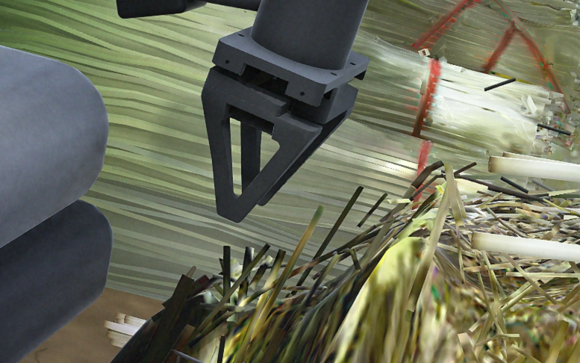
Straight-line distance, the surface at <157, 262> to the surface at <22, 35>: 18 cm.
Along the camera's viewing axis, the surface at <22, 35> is 115 cm out.
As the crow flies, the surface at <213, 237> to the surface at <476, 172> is 19 cm.
